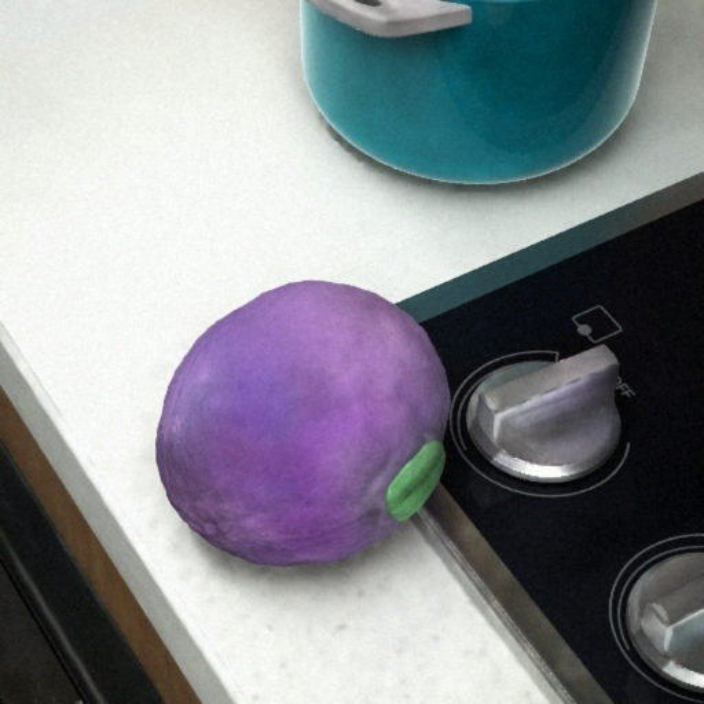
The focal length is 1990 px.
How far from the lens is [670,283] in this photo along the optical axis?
0.59m

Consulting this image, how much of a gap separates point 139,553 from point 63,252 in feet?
0.37

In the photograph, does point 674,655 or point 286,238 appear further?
point 286,238

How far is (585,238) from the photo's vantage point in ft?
1.96

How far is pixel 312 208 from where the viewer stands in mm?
611

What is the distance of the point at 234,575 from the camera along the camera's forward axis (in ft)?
1.70

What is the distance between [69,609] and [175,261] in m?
0.15

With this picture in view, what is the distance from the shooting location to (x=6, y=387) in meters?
0.59

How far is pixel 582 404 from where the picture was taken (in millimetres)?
541

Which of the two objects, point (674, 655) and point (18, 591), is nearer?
point (674, 655)

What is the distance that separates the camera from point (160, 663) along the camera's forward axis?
0.64 metres

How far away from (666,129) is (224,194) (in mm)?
144

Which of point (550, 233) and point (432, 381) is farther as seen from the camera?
point (550, 233)

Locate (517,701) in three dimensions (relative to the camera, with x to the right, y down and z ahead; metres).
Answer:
(0.041, 0.087, 0.496)

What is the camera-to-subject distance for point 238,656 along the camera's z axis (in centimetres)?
50.3

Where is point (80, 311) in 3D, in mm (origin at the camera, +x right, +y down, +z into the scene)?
(-79, -12, 580)

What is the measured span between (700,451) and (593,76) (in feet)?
0.39
